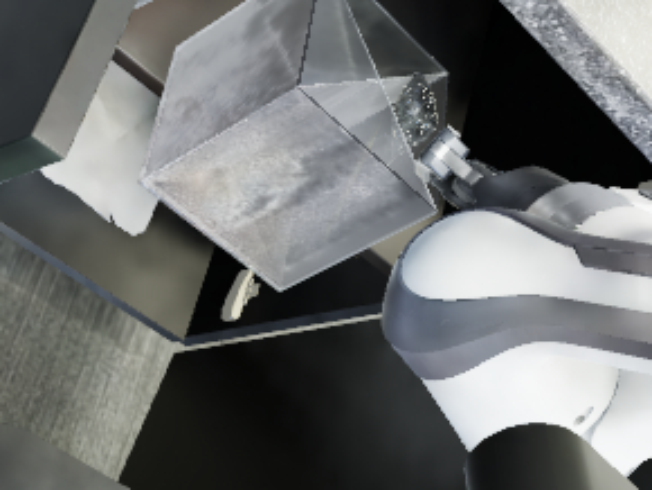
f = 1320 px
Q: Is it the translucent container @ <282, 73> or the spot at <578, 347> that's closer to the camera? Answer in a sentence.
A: Of the translucent container @ <282, 73> and the spot at <578, 347>, the one in front from the camera's view is the spot at <578, 347>.
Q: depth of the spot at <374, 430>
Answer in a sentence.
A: The spot at <374, 430> has a depth from the camera of 120.5 cm.
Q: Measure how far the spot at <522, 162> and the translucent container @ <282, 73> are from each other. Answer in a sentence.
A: The spot at <522, 162> and the translucent container @ <282, 73> sit about 45.3 cm from each other.
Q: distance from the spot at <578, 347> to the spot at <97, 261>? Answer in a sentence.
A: The actual distance between the spot at <578, 347> and the spot at <97, 261> is close to 89.7 cm.
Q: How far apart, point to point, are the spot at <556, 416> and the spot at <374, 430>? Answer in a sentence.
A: Measured point to point, the spot at <556, 416> and the spot at <374, 430> are 54.4 cm apart.
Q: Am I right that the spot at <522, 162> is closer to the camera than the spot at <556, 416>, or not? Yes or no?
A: No.
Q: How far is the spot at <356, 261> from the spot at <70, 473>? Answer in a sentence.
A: The vector from the spot at <356, 261> to the spot at <70, 473> has a length of 79.9 cm.
